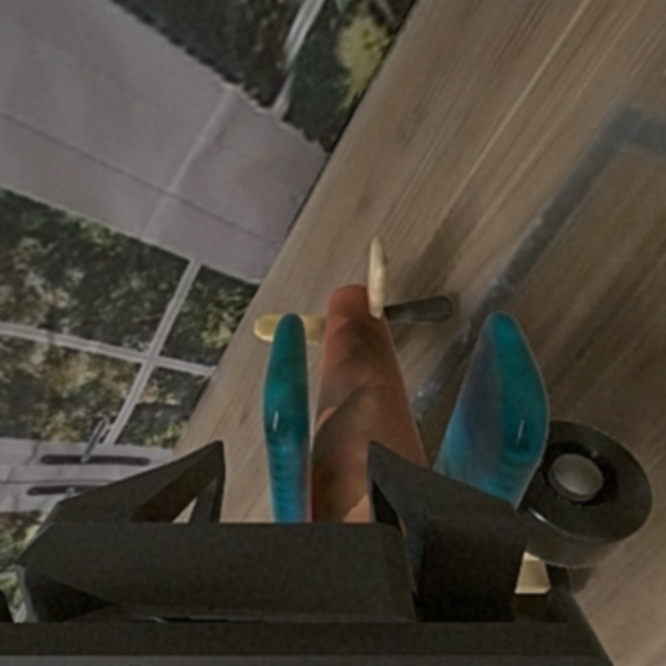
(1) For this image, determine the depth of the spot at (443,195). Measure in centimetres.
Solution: The camera is 44.0 cm from the spot at (443,195).
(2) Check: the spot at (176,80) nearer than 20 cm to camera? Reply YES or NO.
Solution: NO.
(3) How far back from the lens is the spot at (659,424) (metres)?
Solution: Close to 0.291 m.
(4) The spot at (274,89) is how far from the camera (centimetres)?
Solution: Looks like 48.1 cm.
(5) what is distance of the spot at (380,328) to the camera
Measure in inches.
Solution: The depth is 13.8 in.
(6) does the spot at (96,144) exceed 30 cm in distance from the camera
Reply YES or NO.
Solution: YES.
